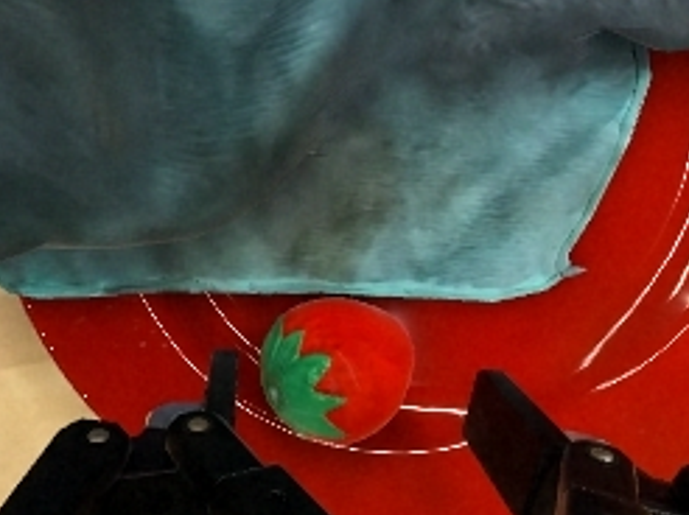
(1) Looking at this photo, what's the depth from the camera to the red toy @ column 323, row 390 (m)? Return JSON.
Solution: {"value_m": 0.159}
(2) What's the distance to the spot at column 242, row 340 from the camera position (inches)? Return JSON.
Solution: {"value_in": 7.7}
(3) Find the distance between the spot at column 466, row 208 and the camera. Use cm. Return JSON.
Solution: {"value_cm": 19.5}
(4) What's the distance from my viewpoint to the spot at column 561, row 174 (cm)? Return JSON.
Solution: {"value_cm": 19.2}
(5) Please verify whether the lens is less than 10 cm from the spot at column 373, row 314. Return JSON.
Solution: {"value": false}
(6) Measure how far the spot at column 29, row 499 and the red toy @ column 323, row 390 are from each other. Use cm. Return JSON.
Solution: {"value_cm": 9.0}
